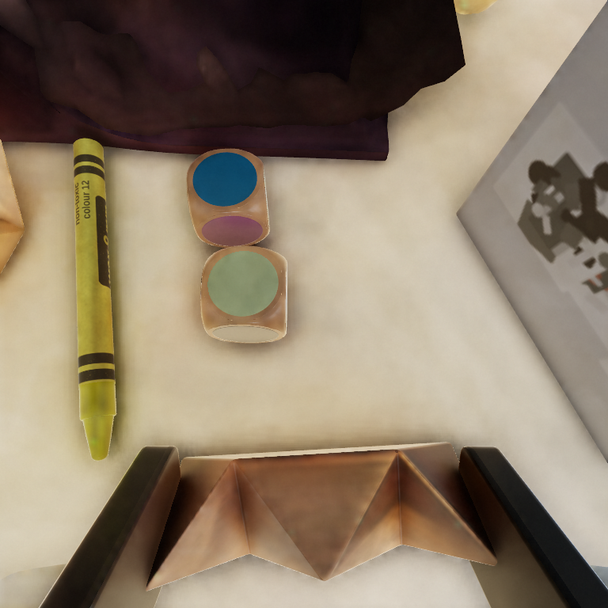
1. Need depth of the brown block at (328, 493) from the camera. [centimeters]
7.2
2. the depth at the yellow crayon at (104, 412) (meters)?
0.093
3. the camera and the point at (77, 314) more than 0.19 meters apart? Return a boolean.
false
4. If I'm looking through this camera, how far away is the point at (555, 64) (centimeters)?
14.2
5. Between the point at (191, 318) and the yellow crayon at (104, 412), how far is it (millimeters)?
31
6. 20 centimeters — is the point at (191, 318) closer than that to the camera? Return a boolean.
true
